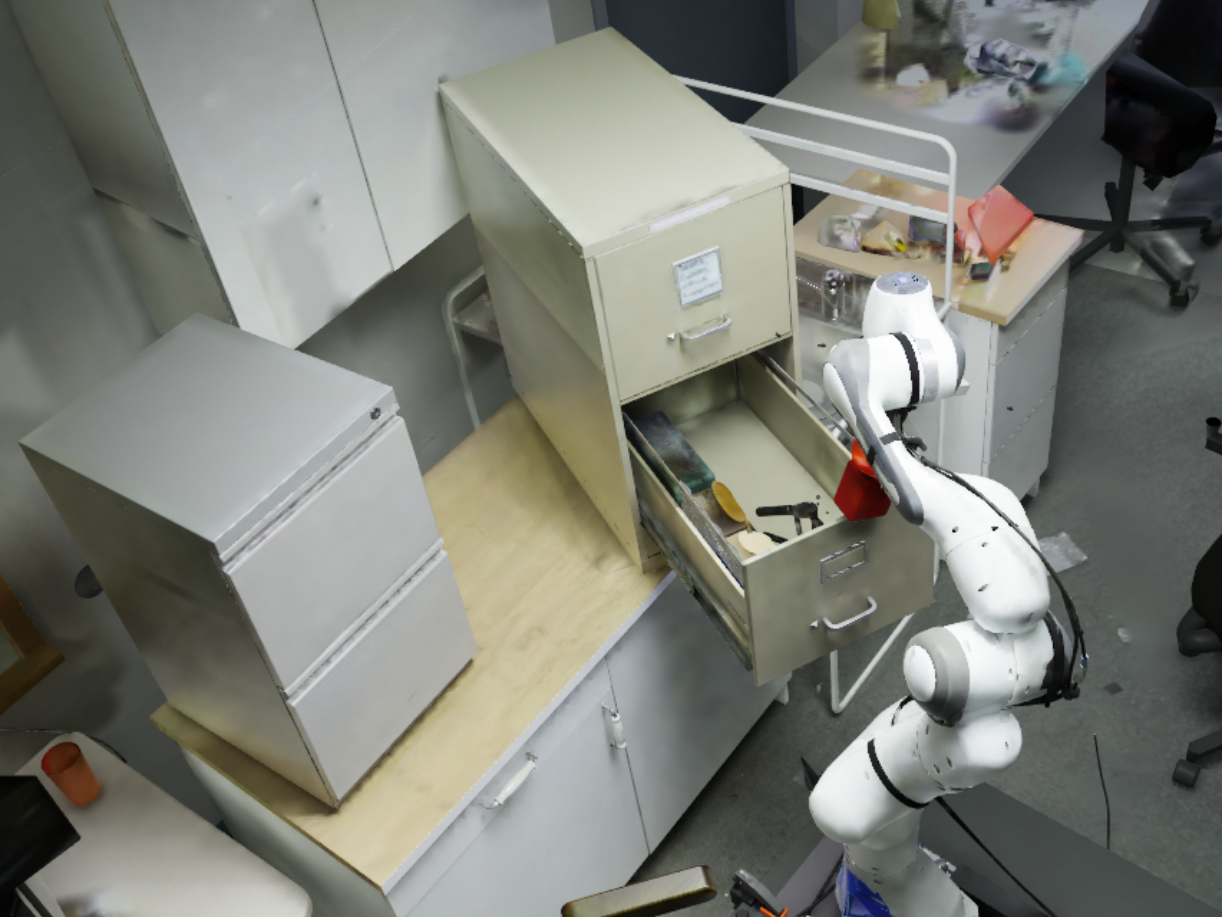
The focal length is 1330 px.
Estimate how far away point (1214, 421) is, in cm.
193.2
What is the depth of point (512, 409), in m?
3.08
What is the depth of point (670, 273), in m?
2.23
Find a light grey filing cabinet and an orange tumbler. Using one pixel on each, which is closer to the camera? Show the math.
Light grey filing cabinet: at (198, 524), depth: about 189.6 cm
Orange tumbler: at (75, 774), depth: about 257.7 cm
Comparison: 189.6 < 257.7
Closer to the camera: light grey filing cabinet
